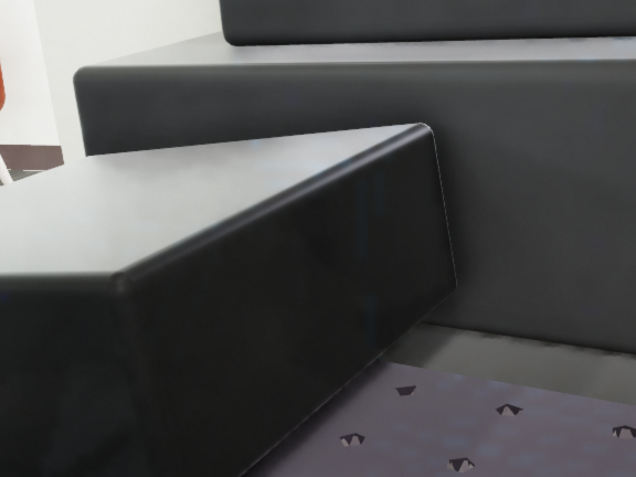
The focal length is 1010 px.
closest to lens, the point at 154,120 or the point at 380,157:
The point at 380,157.
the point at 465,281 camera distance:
28.4cm.
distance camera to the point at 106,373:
17.6cm.
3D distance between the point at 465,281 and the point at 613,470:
9.5cm.
